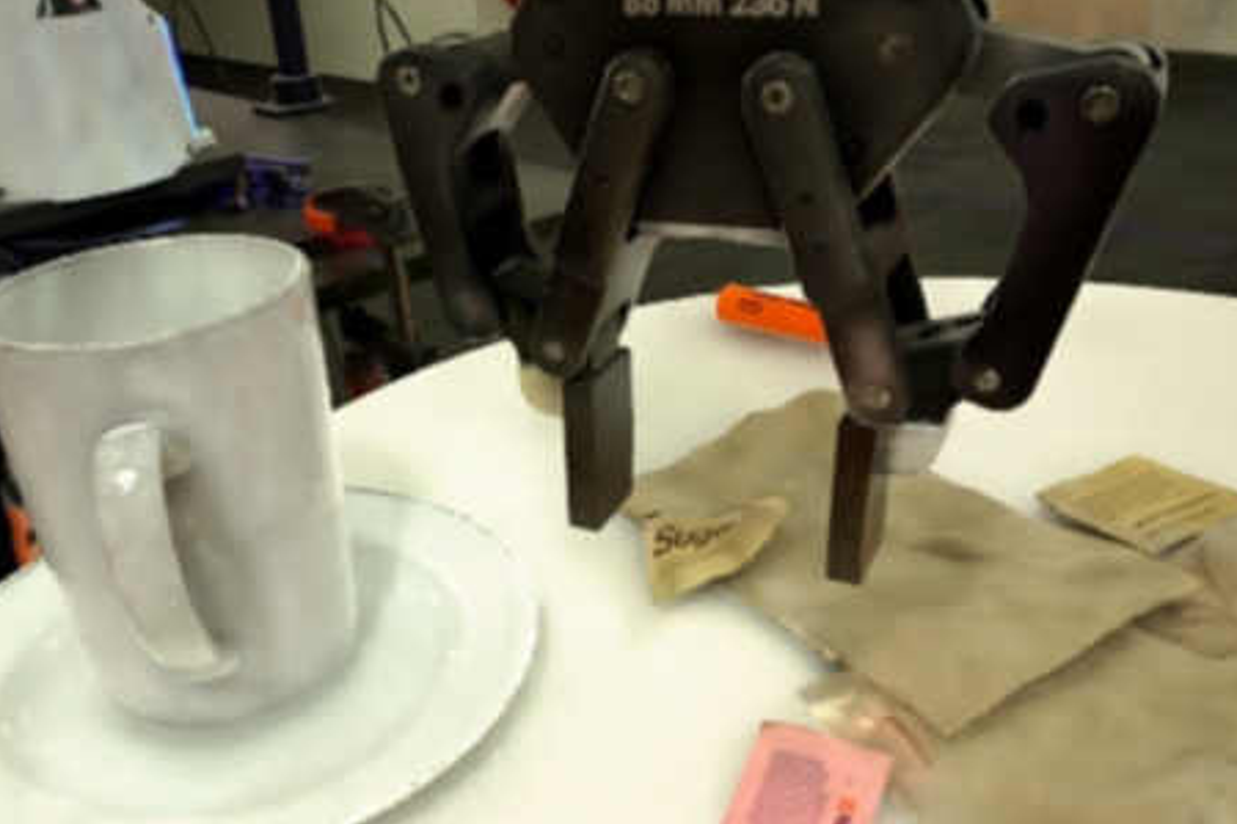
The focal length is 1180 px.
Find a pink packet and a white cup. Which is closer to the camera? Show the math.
Pink packet: at (822, 797), depth ≈ 29.6 cm
White cup: at (144, 434), depth ≈ 26.7 cm
Compare the depths: 26.7 < 29.6
Closer: white cup
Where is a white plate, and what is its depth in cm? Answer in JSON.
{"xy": [436, 635], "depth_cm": 37.7}
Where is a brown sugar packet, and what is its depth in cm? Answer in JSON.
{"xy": [703, 552], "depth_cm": 39.1}
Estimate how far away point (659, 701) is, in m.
0.343
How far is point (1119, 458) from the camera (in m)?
0.441
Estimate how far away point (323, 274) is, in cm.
67.4
